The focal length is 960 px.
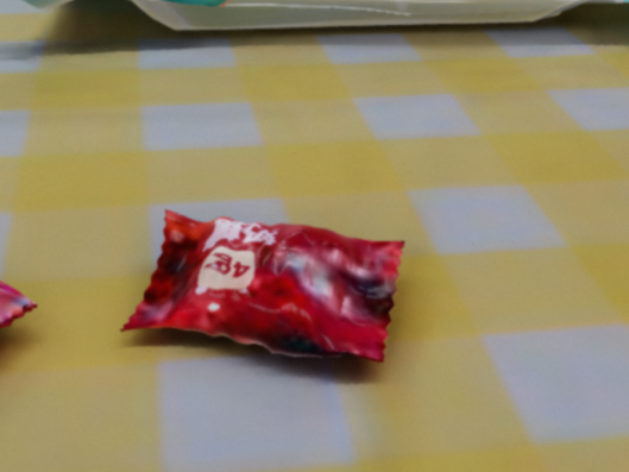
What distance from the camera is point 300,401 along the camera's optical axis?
0.149 meters

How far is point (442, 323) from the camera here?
168 mm

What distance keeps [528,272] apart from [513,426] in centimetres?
4.5

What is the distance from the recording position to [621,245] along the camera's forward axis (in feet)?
0.632

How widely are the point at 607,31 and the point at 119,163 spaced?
0.174 metres

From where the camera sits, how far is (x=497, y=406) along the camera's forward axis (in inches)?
5.86

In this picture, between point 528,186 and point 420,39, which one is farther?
point 420,39

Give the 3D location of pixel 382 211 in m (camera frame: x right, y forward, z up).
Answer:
(0.014, 0.203, 0.005)

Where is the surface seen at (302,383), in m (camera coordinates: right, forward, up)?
(-0.002, 0.153, -0.023)

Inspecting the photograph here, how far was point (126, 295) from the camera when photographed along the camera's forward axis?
173mm

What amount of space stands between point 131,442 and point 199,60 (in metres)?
0.161

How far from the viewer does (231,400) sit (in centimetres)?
14.9

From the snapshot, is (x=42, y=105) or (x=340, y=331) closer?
(x=340, y=331)

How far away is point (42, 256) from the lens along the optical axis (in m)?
0.184

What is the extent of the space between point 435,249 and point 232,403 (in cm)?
6.0

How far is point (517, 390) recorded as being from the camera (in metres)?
0.152

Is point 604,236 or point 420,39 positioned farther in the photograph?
point 420,39
